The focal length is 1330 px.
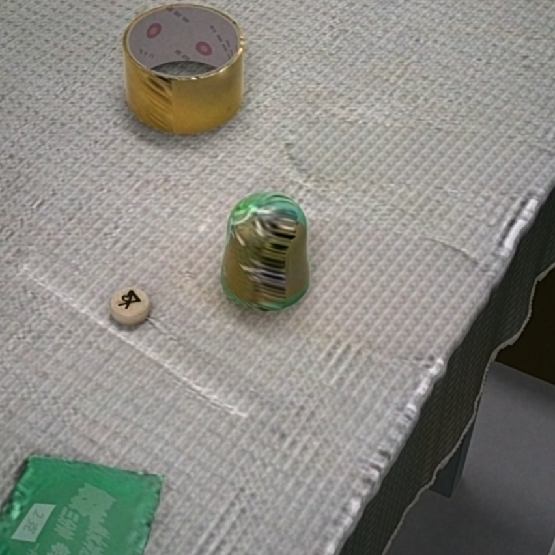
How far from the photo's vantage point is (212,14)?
0.978 meters

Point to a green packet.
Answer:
[64,517]

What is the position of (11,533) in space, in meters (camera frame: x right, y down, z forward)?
(-0.147, 0.141, 0.737)

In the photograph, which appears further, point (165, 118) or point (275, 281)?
point (165, 118)

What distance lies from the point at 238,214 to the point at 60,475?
0.193m

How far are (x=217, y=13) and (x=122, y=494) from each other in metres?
0.386

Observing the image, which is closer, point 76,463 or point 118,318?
point 76,463

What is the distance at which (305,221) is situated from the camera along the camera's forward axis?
836 mm

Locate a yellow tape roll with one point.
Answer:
[180,27]

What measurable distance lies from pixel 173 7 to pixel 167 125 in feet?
0.299

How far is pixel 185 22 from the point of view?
99.0cm

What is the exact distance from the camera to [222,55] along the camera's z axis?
0.999m

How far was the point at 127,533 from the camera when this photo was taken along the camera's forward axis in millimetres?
741

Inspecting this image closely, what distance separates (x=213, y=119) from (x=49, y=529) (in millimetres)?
347

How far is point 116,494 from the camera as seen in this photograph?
0.757 meters

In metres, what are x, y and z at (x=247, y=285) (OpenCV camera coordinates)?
(-0.019, 0.005, 0.844)

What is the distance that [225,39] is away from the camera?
3.230 feet

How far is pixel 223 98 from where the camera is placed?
95.2 centimetres
